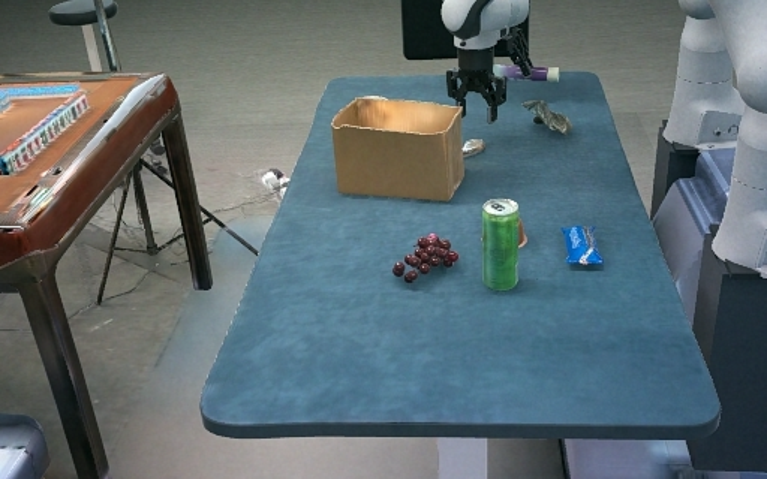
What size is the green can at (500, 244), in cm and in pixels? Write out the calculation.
Physical size ≈ 15.2 cm
Edges: (500, 199), (500, 291)
Size in the image = 291 - 199 = 92 px
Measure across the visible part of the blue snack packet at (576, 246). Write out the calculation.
Physical size ≈ 5.0 cm
Edges: (566, 248), (595, 243)
Size in the image = √((595 - 566)² + (248 - 243)²) = 29 px
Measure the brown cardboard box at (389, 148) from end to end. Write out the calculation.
Physical size ≈ 25.8 cm
Edges: (334, 145), (462, 152)
Size in the image = √((462 - 334)² + (152 - 145)²) = 128 px
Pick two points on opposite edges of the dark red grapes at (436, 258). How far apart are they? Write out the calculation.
Physical size ≈ 7.2 cm
Edges: (417, 244), (449, 267)
Size in the image = √((449 - 417)² + (267 - 244)²) = 39 px
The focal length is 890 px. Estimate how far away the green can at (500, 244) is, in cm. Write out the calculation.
Depth = focal length · physical size / size in the image = 890 · 15.2 / 92 = 147.0 cm
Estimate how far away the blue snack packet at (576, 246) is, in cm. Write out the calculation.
Depth = focal length · physical size / size in the image = 890 · 5.0 / 29 = 153.4 cm
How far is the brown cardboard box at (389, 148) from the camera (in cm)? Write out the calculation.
Depth = focal length · physical size / size in the image = 890 · 25.8 / 128 = 179.4 cm
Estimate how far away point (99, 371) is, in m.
2.579
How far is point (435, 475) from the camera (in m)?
2.136
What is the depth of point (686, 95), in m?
1.869
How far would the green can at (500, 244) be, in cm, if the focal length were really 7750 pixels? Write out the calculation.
Depth = focal length · physical size / size in the image = 7750 · 15.2 / 92 = 1280.4 cm
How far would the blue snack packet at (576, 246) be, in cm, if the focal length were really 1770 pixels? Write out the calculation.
Depth = focal length · physical size / size in the image = 1770 · 5.0 / 29 = 305.2 cm
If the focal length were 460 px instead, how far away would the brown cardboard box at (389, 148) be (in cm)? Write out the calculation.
Depth = focal length · physical size / size in the image = 460 · 25.8 / 128 = 92.7 cm
